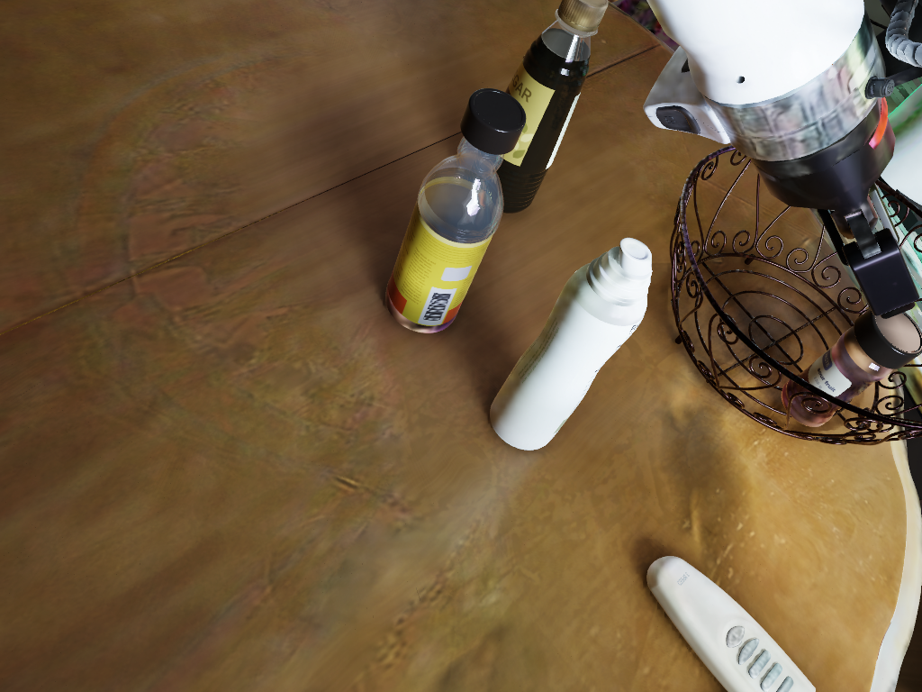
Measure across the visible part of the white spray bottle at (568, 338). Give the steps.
Actual size: about 4.7 cm
Endpoints: (546, 321), (603, 364)
Size in the image = sqrt((603 - 546)^2 + (364 - 321)^2) = 71 px
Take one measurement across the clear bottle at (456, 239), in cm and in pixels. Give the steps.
Actual size: about 5.9 cm
Endpoints: (408, 223), (486, 249)
Size in the image = sqrt((486 - 408)^2 + (249 - 223)^2) = 82 px
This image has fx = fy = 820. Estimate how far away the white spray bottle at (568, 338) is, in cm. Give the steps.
Distance from the camera = focal length * actual size / size in the image = 820 * 4.7 / 71 = 54.3 cm
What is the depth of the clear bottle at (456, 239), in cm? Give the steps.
Distance from the camera = focal length * actual size / size in the image = 820 * 5.9 / 82 = 59.0 cm
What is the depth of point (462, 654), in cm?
52.2
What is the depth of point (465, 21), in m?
0.933
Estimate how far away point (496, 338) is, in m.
0.679
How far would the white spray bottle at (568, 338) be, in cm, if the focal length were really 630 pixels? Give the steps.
Distance from the camera = focal length * actual size / size in the image = 630 * 4.7 / 71 = 41.7 cm
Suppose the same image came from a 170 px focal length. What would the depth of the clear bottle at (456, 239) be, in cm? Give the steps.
Distance from the camera = focal length * actual size / size in the image = 170 * 5.9 / 82 = 12.2 cm
